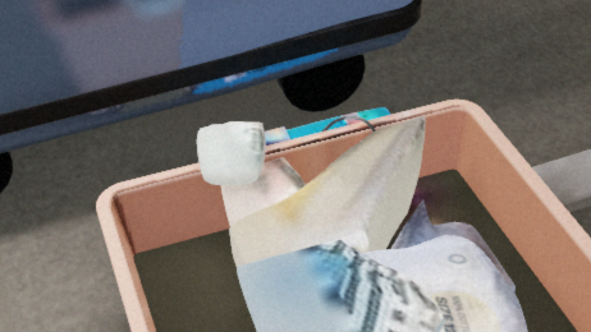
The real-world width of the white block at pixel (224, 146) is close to 6.7 cm.
